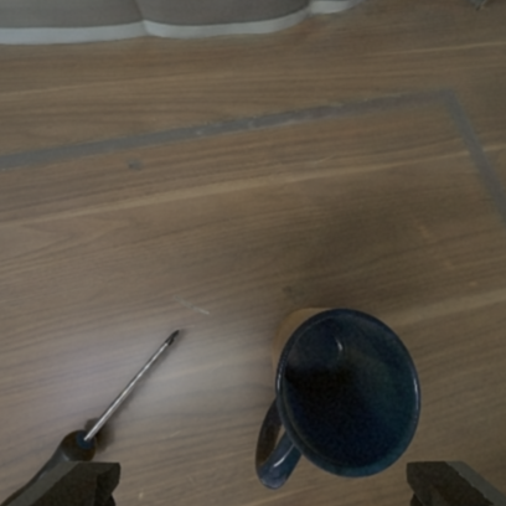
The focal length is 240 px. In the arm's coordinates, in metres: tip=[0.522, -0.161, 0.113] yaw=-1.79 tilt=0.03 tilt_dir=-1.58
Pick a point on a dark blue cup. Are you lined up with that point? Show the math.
Dark blue cup: pixel (344, 354)
Where the gripper would land: (258, 352)
Error right in the image ≈ 0.080 m
Error up in the image ≈ 0.000 m
Image right, in the arm's axes = (cos(yaw), sin(yaw)) = (cos(-1.79), sin(-1.79)) = (-0.217, -0.976)
Image up, in the arm's axes = (-sin(yaw), cos(yaw)) = (0.976, -0.217)
Move = error right × image right + error up × image up = 0.080 × (-0.217, -0.976) + 0.000 × (0.976, -0.217) = (-0.017, -0.078) m
New position = tip + move = (0.522, -0.161) + (-0.017, -0.078) = (0.505, -0.239) m
Distance to move = √((-0.017)² + (-0.078)²) = 0.080 m
Lined up (within 0.02 m)? 0.080 ≥ 0.02, so no
